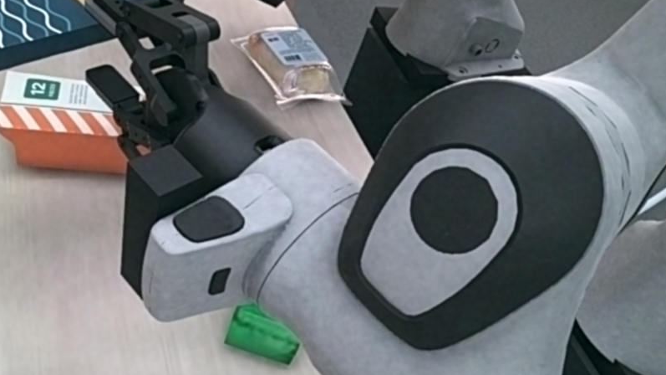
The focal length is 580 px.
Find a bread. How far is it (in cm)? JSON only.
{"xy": [279, 49], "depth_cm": 73.1}
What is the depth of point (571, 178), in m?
0.20
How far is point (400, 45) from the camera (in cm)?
85.2
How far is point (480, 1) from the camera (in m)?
0.78
